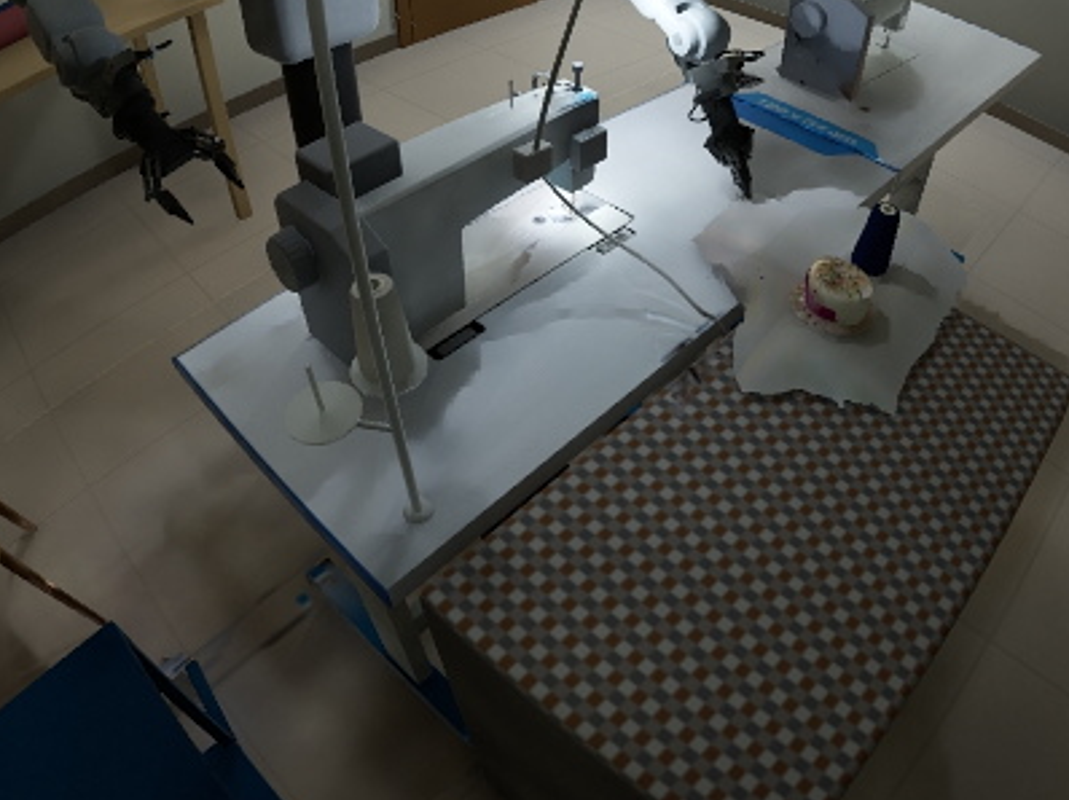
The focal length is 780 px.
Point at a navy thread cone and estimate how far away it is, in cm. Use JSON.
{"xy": [866, 256], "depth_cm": 110.6}
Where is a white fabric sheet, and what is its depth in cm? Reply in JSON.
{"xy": [769, 261], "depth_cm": 114.5}
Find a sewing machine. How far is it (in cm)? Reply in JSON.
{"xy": [823, 63], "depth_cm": 155.5}
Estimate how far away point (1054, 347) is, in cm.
225.5
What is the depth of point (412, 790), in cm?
131.5
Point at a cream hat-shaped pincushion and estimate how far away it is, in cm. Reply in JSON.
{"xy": [842, 299], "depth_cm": 100.7}
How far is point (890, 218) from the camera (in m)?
1.054
